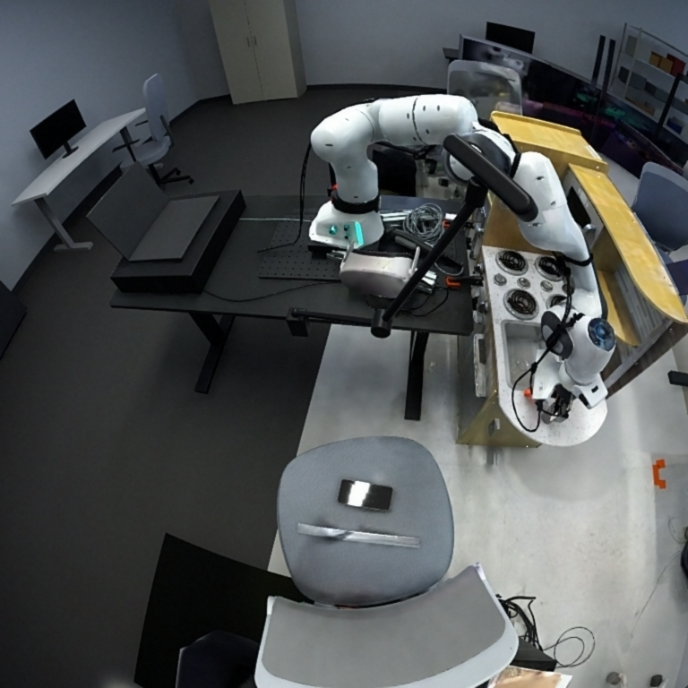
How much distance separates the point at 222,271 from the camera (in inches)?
41.11

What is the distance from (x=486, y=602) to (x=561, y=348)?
0.52 metres

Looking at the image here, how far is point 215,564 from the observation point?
3.776ft

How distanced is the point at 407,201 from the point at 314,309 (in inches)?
22.77

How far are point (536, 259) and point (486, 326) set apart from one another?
14.69 inches

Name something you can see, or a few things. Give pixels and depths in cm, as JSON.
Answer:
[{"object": "laptop", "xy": [128, 226], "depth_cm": 97.5}, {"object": "coiled grey cable", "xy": [426, 210], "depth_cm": 102.7}, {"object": "phone", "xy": [348, 489], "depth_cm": 88.2}, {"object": "headset", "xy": [356, 268], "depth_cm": 80.0}, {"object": "chair", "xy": [333, 655], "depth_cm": 43.0}, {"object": "metal strip", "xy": [301, 528], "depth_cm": 83.6}]

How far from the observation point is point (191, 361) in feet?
5.55

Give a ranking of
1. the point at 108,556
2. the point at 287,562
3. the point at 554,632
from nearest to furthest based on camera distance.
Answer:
the point at 287,562 < the point at 554,632 < the point at 108,556

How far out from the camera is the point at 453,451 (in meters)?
1.36

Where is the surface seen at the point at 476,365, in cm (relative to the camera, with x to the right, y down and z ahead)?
(44.5, 7.4, 109.2)

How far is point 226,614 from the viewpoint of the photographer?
1.03m

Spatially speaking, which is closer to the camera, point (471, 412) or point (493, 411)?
point (493, 411)

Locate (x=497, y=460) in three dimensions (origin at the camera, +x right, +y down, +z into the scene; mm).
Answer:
(664, 501, 1317)

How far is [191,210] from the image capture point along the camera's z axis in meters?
1.09

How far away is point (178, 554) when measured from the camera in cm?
116.9

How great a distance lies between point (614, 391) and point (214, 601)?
5.444 feet

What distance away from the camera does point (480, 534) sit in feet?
3.80
